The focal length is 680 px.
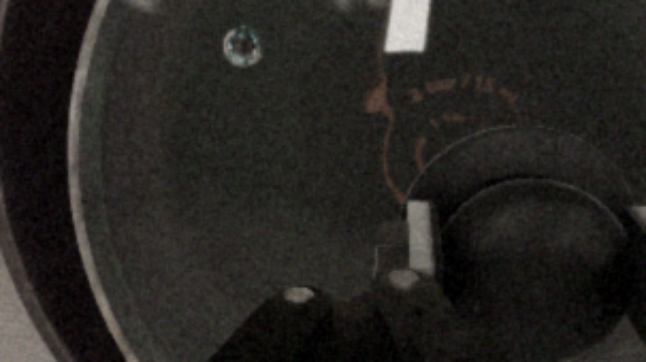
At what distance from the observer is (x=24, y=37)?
212 millimetres

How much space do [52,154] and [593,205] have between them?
0.182 metres

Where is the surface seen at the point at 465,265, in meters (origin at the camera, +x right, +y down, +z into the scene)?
(0.031, 0.018, 0.145)

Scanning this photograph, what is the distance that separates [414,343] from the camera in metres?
0.098

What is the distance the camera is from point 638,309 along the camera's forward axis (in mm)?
145

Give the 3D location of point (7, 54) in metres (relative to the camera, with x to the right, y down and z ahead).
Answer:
(-0.094, -0.038, 0.207)

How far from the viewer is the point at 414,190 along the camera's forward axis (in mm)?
167

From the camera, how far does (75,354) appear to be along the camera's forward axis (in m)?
0.243

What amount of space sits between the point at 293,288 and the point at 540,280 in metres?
0.055

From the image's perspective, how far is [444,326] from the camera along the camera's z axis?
10.9cm

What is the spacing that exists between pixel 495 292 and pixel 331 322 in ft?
0.146

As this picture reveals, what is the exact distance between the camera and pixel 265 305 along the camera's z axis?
0.380 feet

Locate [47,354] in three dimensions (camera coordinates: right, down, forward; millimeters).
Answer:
(-123, 78, 314)

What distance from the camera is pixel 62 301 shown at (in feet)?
0.801

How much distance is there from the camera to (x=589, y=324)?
0.477 ft

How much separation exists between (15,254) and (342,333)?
15.1 cm
